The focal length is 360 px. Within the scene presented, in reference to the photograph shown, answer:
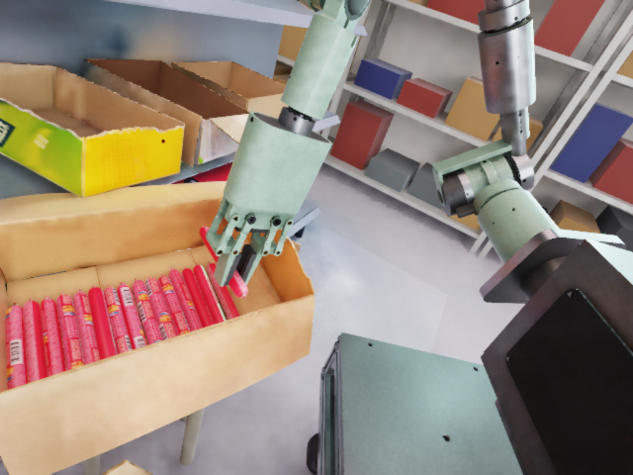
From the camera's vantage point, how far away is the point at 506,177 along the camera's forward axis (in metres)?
0.624

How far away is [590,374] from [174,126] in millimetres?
682

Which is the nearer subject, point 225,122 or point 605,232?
point 225,122

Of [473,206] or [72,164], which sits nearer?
[72,164]

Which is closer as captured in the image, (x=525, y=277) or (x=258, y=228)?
(x=258, y=228)

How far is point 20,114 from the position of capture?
502mm

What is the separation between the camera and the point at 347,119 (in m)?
2.025

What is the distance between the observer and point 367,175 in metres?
2.051

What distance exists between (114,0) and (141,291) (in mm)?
370

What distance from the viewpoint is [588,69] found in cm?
141.3

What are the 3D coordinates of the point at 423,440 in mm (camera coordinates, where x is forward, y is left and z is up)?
(568, -170, -322)

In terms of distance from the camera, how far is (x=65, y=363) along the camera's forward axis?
0.424 metres

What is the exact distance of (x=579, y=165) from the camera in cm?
158.8

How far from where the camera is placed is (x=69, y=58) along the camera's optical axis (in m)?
0.717

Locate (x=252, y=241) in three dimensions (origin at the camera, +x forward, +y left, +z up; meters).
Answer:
(0.453, 0.081, -0.006)

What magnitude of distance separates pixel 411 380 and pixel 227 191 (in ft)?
1.628

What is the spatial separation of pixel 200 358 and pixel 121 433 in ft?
0.346

